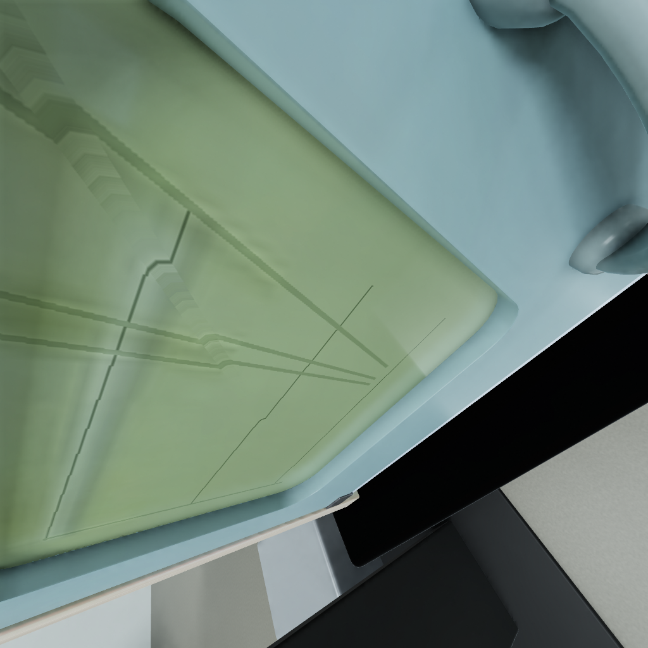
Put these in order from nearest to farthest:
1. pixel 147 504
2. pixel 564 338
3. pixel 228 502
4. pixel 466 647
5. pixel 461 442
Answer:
pixel 147 504
pixel 228 502
pixel 564 338
pixel 461 442
pixel 466 647

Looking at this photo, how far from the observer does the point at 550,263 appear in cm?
7.6

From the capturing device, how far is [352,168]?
41 mm

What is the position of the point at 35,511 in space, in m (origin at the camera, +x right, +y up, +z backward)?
(-0.079, -0.051, -0.073)

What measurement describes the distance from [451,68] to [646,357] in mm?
187

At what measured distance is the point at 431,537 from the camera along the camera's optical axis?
486 mm

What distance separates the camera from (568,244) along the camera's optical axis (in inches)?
2.85

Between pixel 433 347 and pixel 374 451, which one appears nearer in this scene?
pixel 433 347

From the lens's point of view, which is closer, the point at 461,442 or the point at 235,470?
the point at 235,470

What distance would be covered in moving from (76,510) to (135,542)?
44 mm

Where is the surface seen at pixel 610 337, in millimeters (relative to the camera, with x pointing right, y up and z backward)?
(156, -7, -145)

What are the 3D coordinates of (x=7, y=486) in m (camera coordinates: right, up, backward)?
(-0.074, -0.038, -0.062)

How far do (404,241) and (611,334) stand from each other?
0.541 feet

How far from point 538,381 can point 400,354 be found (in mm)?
126

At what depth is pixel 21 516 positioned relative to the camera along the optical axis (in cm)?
7.2

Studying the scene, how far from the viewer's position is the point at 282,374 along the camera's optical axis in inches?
2.98

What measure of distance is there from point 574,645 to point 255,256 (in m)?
0.723

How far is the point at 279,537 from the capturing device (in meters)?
0.697

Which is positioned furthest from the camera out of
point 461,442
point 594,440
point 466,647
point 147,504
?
point 594,440

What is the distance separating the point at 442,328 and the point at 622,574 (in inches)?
23.98

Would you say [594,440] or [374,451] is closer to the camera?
[374,451]

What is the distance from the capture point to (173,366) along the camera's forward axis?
0.057m

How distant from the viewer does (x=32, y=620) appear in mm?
107
